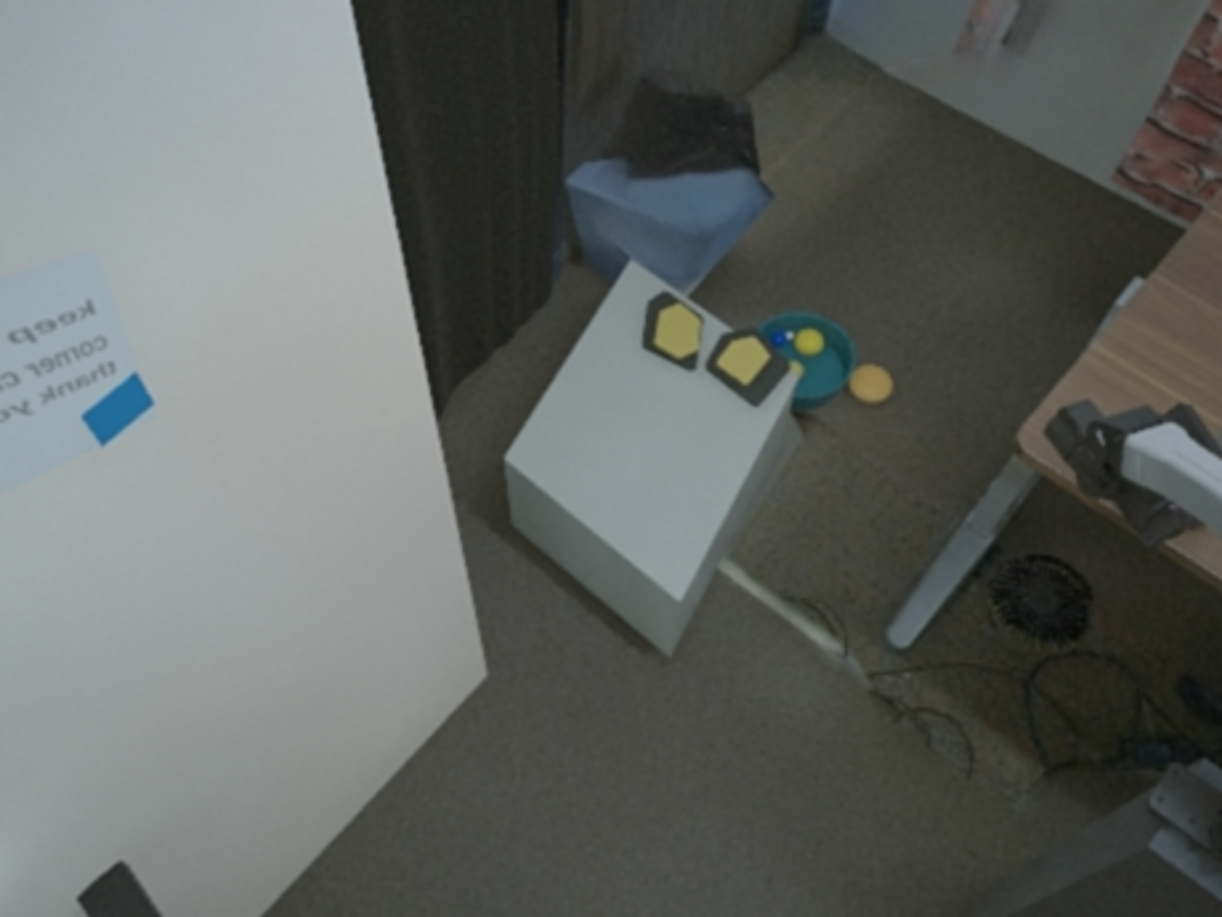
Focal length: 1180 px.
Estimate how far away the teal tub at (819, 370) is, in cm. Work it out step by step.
Real size ≈ 23.5 cm
Edge pixels: (794, 312), (831, 401)
Size in the image = √((831 − 794)² + (401 − 312)²) = 96 px
Depth = focal length × real size ÷ size in the image = 1180 × 23.5 ÷ 96 = 288.9 cm
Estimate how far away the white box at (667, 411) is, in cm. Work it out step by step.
Real size ≈ 61.7 cm
Edge pixels: (575, 578), (719, 319)
Size in the image = √((719 − 575)² + (578 − 319)²) = 296 px
Depth = focal length × real size ÷ size in the image = 1180 × 61.7 ÷ 296 = 246.0 cm
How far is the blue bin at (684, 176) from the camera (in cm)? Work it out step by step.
Real size ≈ 53.3 cm
Edge pixels: (604, 278), (740, 93)
Size in the image = √((740 − 604)² + (278 − 93)²) = 230 px
Depth = focal length × real size ÷ size in the image = 1180 × 53.3 ÷ 230 = 273.5 cm
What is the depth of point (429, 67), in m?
1.897
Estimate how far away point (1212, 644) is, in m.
2.406
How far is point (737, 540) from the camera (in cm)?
254.5
